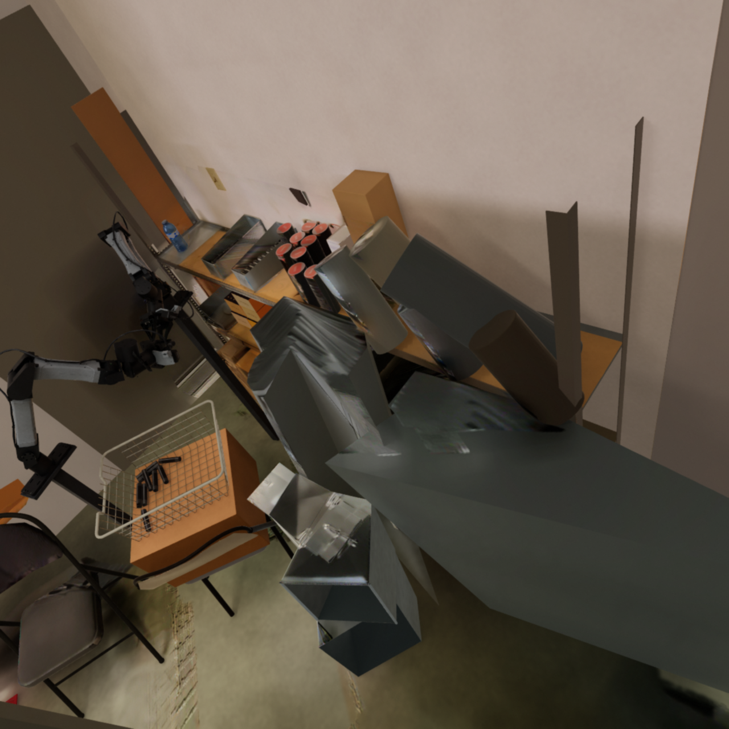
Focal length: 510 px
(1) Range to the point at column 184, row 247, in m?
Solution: 2.53 metres
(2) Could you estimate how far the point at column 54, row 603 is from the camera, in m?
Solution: 2.19 metres
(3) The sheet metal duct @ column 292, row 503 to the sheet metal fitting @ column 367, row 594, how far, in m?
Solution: 0.41 metres
